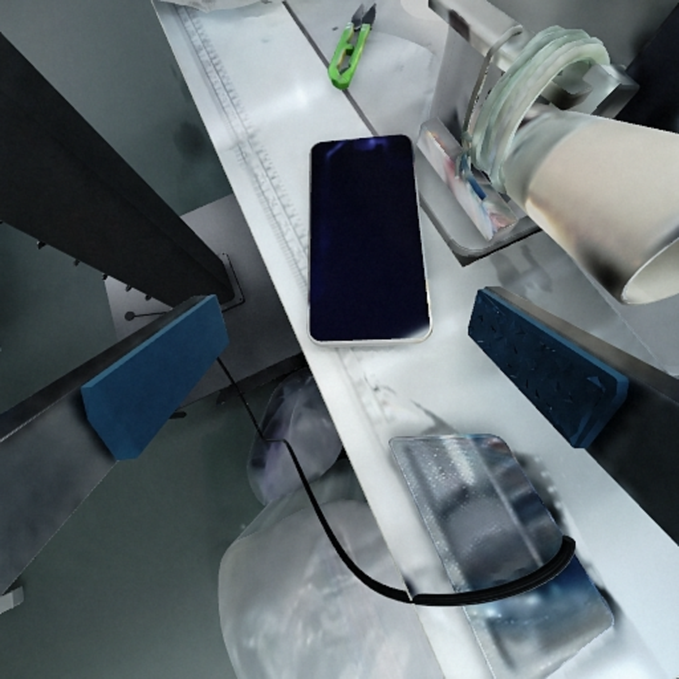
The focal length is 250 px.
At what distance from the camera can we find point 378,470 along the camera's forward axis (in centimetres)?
14.1

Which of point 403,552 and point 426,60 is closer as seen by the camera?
point 403,552

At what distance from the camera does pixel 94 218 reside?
36.6 centimetres

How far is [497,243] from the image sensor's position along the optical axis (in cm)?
17.0

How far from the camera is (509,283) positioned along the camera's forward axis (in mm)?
162

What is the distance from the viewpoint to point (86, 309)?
1.072 m

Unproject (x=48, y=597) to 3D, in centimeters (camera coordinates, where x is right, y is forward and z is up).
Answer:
(-95.1, 82.3, -84.2)

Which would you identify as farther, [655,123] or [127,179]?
[127,179]

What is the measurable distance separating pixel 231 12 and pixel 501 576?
0.500 m

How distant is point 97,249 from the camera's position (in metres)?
0.410

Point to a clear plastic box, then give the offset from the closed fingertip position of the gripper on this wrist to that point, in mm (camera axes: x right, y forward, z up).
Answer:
(470, 486), offset (66, 35, -85)

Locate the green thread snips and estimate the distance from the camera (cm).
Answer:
(365, 23), 23.0 cm

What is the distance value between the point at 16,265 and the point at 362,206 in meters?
1.808

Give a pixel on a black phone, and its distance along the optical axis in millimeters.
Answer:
(356, 268), 162 millimeters

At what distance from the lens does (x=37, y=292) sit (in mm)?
1112

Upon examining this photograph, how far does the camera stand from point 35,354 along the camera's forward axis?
1.040 m

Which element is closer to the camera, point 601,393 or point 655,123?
point 601,393

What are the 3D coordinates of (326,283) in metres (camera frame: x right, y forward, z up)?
(-0.008, 0.161, 0.036)

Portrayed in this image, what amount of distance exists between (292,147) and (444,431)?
238 mm

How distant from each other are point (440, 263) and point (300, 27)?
28.8cm
